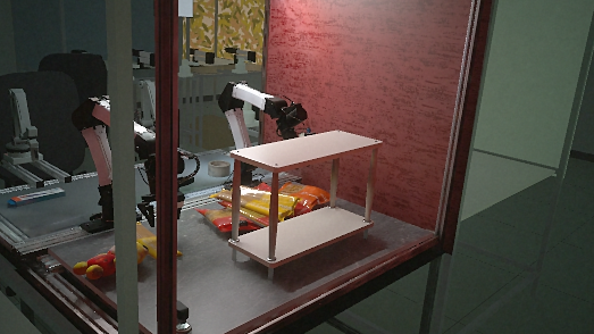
Seen from the camera, the spot at (231, 122) lies at a depth of 2.24m.
The red pasta bag at (217, 217) sits 1.87m from the camera.
The image puts the plush toy at (93, 267) at a depth of 1.44m.
From the camera's viewpoint, the closer of the spot at (436, 235) and the spot at (344, 283) is the spot at (344, 283).
